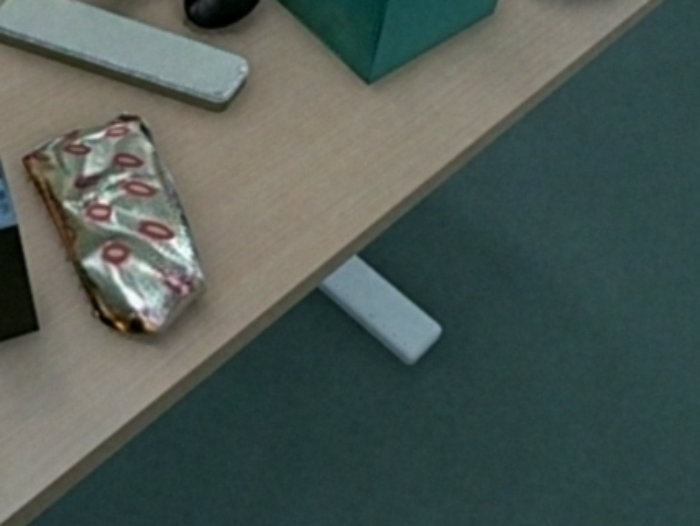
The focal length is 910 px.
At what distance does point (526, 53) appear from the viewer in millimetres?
732

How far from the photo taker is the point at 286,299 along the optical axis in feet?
1.908

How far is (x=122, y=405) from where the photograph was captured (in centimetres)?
51.8

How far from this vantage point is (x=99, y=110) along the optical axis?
2.063ft

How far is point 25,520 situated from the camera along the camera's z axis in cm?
49.7

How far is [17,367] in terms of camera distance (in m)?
0.520

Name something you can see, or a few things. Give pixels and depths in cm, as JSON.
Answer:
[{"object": "flat case", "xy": [58, 36], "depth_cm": 63.4}, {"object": "gold snack bag", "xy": [115, 211], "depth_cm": 55.2}]

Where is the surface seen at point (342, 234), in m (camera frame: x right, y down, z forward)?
(-0.005, -0.020, 0.604)

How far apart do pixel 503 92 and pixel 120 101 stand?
29.1 cm

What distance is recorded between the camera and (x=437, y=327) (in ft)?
4.475

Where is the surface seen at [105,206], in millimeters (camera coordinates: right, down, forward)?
(-149, -36, 556)

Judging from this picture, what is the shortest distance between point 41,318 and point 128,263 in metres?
0.059

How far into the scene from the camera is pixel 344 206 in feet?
2.024
